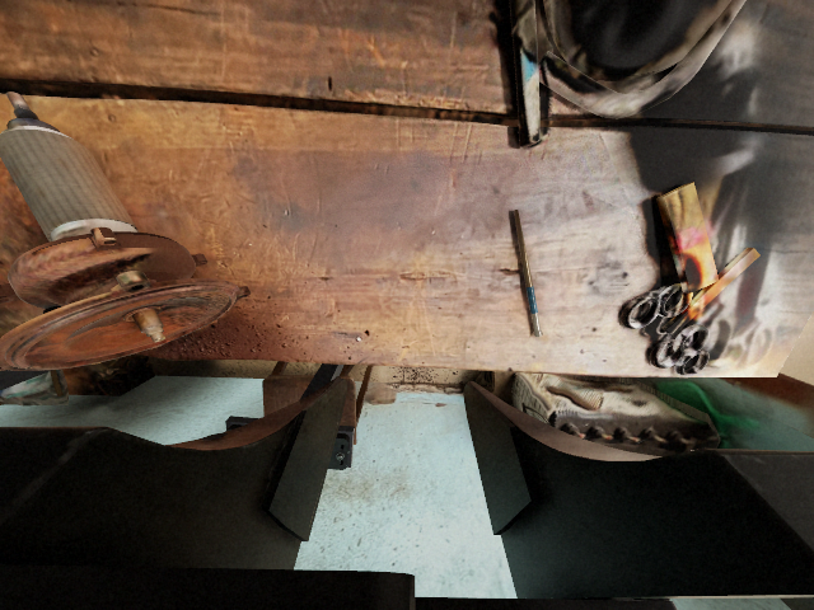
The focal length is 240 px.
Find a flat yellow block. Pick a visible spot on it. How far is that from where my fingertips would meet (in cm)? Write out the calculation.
Where the fingertips would meet: at (404, 381), depth ≈ 13.7 cm
Flat yellow block: at (689, 270), depth ≈ 32.5 cm
Ahead = object depth - fingertip depth = 32.5 - 13.7 = 18.8 cm
Right of the fingertips ≈ 38.7 cm
Down from the fingertips ≈ -9.0 cm
Straight-line distance = √(ahead² + right² + down²) = √(18.8² + 38.7² + (-9.0)²) = 44.0 cm
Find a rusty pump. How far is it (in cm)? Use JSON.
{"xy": [73, 277], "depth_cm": 21.6}
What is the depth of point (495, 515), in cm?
9.4
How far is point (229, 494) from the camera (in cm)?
5.3
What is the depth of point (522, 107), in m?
0.27
